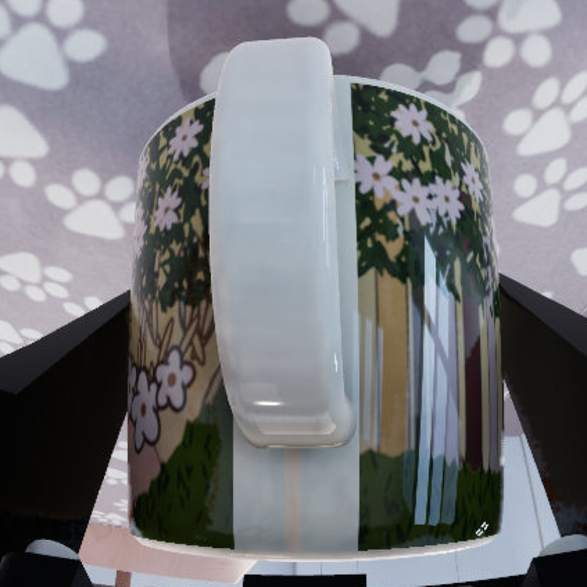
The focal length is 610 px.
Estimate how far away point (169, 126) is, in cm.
11.6
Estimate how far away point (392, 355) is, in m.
0.086
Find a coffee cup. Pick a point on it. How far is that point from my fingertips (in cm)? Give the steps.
Where the fingertips would meet: at (316, 302), depth ≈ 13.9 cm
Coffee cup: at (262, 333), depth ≈ 6.2 cm
Forward = object depth - fingertip depth = 6.2 - 13.9 = -7.7 cm
Right of the fingertips ≈ -1.0 cm
Down from the fingertips ≈ -0.9 cm
Straight-line distance = sqrt(forward^2 + right^2 + down^2) = sqrt((-7.7)^2 + (-1.0)^2 + (-0.9)^2) = 7.8 cm
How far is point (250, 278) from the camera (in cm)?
6.2
